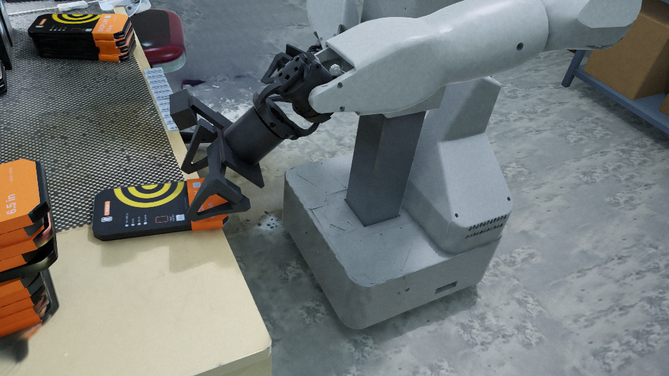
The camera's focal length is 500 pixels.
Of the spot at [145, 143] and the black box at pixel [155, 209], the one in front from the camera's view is the black box at pixel [155, 209].
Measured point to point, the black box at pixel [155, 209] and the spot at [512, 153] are 1.85 m apart.
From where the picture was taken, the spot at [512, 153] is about 2.20 m away.
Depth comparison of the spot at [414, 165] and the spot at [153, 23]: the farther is the spot at [153, 23].
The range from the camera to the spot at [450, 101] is 1.32 m.
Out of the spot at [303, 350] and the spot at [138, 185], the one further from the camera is the spot at [303, 350].
